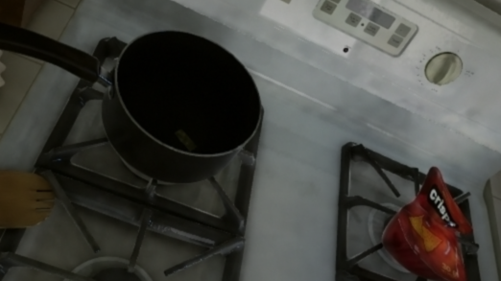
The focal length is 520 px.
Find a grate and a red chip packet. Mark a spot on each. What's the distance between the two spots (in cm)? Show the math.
Grate: pixel (345, 206), depth ≈ 76.7 cm
Red chip packet: pixel (429, 213), depth ≈ 71.7 cm
Difference across the image ≈ 11.0 cm
Depth difference = 76.7 − 71.7 = 5.0 cm
Total distance = √(difference across the image² + depth difference²) = √(11.0² + 5.0²) = 12.1 cm
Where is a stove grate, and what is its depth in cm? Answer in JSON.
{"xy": [110, 204], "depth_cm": 60.1}
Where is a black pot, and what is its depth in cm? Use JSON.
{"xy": [153, 105], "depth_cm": 68.0}
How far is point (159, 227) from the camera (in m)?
0.619
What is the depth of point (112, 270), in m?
0.564
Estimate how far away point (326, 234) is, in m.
0.733
